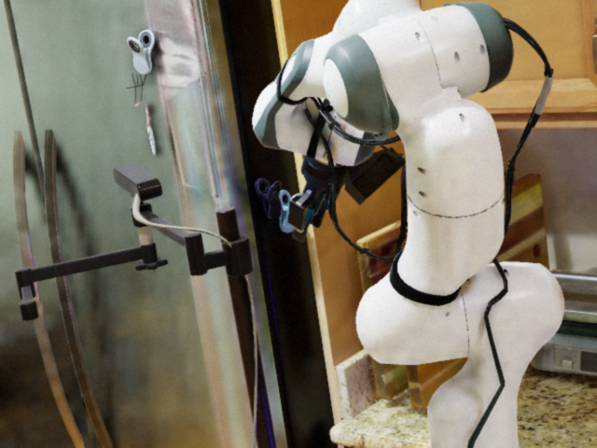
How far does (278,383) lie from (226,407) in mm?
103

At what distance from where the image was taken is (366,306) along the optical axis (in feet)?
4.81

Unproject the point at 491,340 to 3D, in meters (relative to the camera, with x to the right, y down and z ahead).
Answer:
(0.227, 0.137, 1.418)

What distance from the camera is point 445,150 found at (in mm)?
1291

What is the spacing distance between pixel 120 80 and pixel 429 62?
0.86 m

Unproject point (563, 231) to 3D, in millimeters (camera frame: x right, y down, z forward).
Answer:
(550, 15, 2496)

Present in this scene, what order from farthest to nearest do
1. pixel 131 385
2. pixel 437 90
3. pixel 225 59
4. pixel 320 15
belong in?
pixel 131 385 > pixel 320 15 > pixel 225 59 > pixel 437 90

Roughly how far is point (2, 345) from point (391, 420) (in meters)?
0.84

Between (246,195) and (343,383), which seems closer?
(246,195)

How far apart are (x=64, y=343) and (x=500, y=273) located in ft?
3.72

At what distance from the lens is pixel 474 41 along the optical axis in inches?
52.06

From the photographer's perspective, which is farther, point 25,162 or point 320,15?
point 25,162

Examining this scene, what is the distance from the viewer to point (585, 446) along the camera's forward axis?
6.374 ft

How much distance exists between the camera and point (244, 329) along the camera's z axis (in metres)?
1.62

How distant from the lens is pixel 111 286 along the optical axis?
2.20m

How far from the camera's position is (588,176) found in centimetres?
242.8

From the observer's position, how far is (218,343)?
6.803ft
